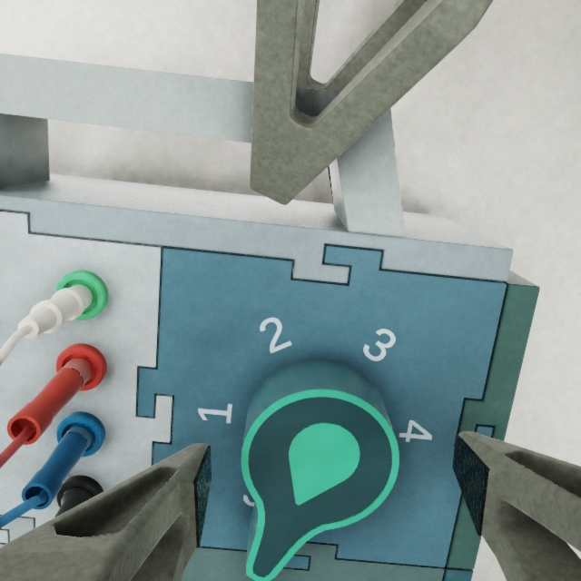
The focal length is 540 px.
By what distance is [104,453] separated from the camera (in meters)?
0.171

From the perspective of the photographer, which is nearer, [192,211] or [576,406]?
[192,211]

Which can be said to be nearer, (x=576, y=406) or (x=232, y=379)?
(x=232, y=379)

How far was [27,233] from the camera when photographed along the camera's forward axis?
0.153 m

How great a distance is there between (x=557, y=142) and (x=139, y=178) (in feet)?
0.574

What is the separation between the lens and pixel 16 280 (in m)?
0.156

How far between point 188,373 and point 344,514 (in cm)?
6.1

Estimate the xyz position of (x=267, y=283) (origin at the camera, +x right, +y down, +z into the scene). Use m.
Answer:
(-0.007, -0.002, 0.157)

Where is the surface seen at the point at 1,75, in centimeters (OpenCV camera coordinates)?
(-7.6, -5.6, 14.2)

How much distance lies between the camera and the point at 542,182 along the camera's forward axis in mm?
229

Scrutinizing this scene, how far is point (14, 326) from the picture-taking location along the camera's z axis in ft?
0.524

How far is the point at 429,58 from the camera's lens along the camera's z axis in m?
0.109

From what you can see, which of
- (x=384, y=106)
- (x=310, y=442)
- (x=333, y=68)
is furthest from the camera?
(x=333, y=68)

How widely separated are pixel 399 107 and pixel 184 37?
0.296 ft

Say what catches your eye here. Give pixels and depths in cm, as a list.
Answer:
- red plug (57, 387): 14.1 cm
- white plug (52, 315): 12.8 cm
- blue wire (29, 504): 13.4 cm
- blue plug (57, 465): 14.6 cm
- red wire (25, 432): 12.7 cm

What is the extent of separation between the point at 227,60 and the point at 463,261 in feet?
0.418

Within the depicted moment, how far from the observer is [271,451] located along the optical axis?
0.146 metres

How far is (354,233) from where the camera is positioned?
153 mm
